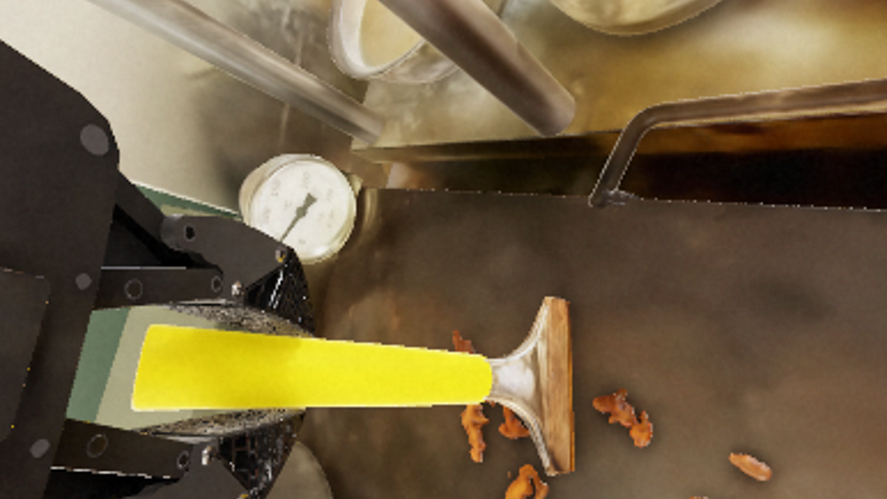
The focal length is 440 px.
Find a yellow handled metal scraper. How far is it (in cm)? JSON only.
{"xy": [267, 373], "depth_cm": 15.8}
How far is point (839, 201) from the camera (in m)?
0.26
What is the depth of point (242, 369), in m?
0.15
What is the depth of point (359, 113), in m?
0.49
